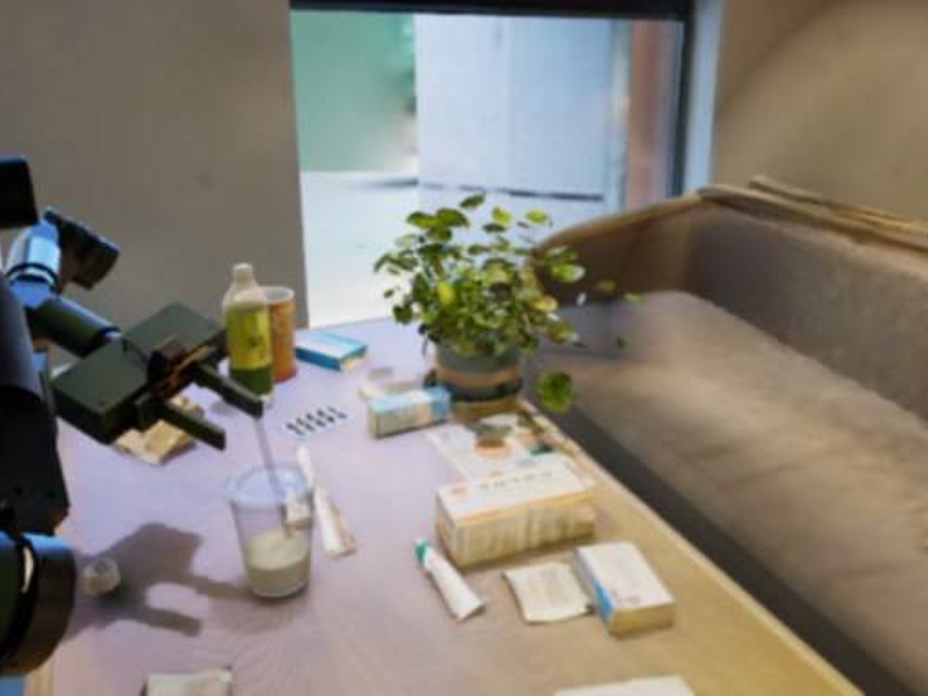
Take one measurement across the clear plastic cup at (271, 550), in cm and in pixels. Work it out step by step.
Physical size ≈ 6.6 cm
Edge pixels: (241, 555), (311, 544)
Size in pixels = √((311 - 241)² + (555 - 544)²) = 71 px
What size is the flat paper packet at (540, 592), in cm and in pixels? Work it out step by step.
Physical size ≈ 7.0 cm
Edge pixels: (511, 598), (580, 586)
Size in pixels = √((580 - 511)² + (598 - 586)²) = 70 px
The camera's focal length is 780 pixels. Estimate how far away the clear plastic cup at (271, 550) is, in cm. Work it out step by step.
Distance = focal length · physical size / size in pixels = 780 · 6.6 / 71 = 72.5 cm
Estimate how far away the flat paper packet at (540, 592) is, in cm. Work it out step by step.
Distance = focal length · physical size / size in pixels = 780 · 7.0 / 70 = 78.0 cm
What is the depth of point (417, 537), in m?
0.83
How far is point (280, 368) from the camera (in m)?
1.23
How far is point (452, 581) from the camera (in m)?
0.78
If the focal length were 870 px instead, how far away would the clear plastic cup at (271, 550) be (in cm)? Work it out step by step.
Distance = focal length · physical size / size in pixels = 870 · 6.6 / 71 = 80.9 cm
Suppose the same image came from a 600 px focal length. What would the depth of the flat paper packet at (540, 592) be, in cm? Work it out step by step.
Distance = focal length · physical size / size in pixels = 600 · 7.0 / 70 = 60.0 cm
